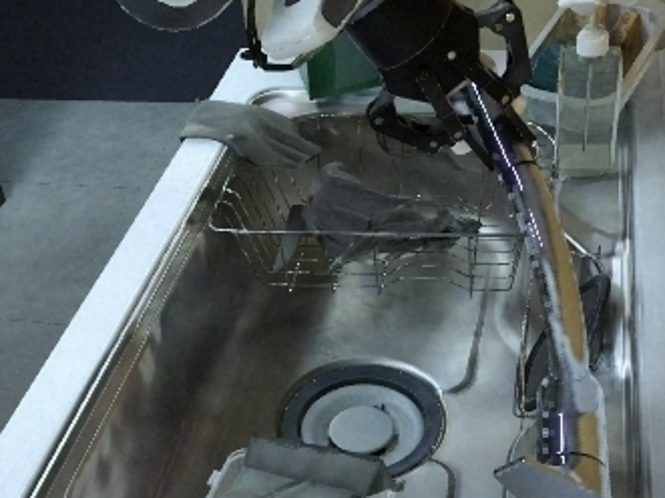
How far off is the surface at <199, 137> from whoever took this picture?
1.30 m.

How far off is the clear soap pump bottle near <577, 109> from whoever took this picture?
1.13 m.

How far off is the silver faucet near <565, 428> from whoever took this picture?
0.75 m.

